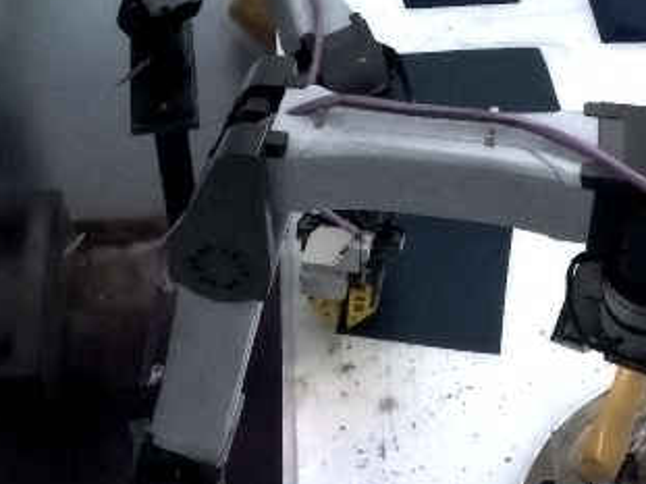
Quick one: how much further out is the spot at pixel (x=13, y=320) than the spot at pixel (x=302, y=406)?
[A] 644 millimeters [B] 936 millimeters [C] 443 millimeters [D] 1360 millimeters
Answer:
[B] 936 millimeters
How far is the spot at pixel (x=595, y=115) from me, looking through this camera?
[A] 960 millimeters [B] 621 millimeters
Answer:
[B] 621 millimeters
Determine whether the spot at pixel (x=458, y=144) or the spot at pixel (x=516, y=435) is closer to the camera.
[A] the spot at pixel (x=516, y=435) [B] the spot at pixel (x=458, y=144)
Answer:
[B] the spot at pixel (x=458, y=144)
Determine whether the spot at pixel (x=572, y=127) or the spot at pixel (x=426, y=389) is closer to the camera.
[A] the spot at pixel (x=426, y=389) [B] the spot at pixel (x=572, y=127)
Answer:
[B] the spot at pixel (x=572, y=127)
How far off is the spot at pixel (x=572, y=127) from the spot at pixel (x=302, y=406)?
[A] 968 millimeters [B] 517 millimeters
Answer:
[B] 517 millimeters
